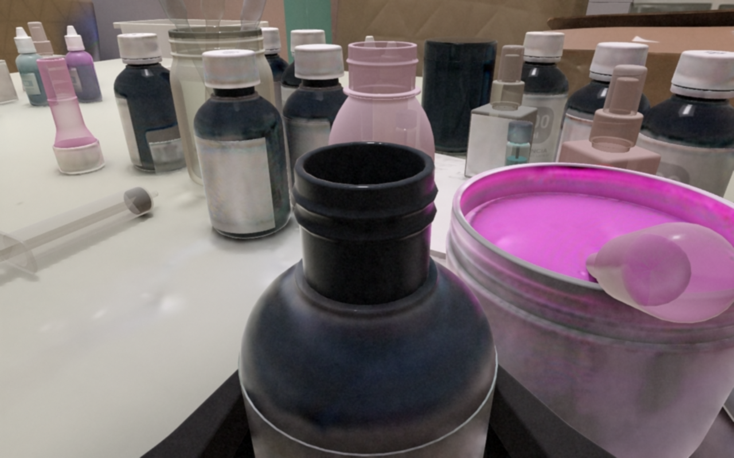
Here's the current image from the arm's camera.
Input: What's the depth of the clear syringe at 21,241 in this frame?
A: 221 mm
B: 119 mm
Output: A
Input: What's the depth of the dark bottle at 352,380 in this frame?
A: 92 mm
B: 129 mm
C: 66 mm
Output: C
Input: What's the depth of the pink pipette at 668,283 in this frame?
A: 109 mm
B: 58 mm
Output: B
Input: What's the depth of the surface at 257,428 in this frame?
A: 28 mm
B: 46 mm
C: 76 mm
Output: C
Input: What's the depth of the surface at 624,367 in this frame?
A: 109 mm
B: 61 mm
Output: A
